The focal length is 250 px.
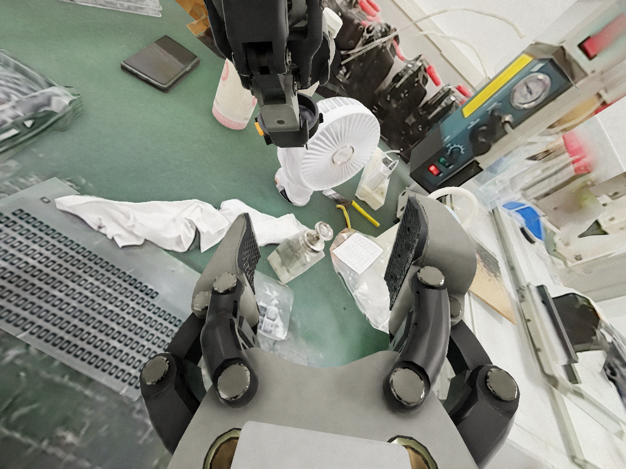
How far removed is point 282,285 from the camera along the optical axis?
14.47 inches

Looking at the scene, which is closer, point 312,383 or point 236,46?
point 312,383

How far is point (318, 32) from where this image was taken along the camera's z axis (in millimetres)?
111

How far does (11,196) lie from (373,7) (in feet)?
3.115

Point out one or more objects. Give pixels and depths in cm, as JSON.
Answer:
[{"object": "black phone", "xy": [158, 65], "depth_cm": 44.6}, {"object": "clear glass bottle", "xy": [288, 255], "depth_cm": 33.7}, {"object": "white cloth", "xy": [101, 215], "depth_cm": 27.3}]

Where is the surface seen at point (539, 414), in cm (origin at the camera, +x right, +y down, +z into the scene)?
(28.4, 22.6, 31.0)

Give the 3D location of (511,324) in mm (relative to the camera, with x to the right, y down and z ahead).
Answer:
(315, 143, 391)

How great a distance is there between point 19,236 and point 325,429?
34.1cm

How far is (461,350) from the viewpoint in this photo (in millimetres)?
81

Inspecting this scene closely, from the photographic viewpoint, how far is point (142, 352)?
245 millimetres

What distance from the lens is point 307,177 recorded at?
38.7 centimetres

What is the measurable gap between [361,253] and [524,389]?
0.907 feet

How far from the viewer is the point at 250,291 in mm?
102

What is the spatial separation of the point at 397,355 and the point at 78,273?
31.6 centimetres

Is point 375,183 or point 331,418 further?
point 375,183

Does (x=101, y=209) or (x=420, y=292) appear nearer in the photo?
(x=420, y=292)

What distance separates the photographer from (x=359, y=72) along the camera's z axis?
2.386 feet

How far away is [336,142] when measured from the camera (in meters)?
0.348
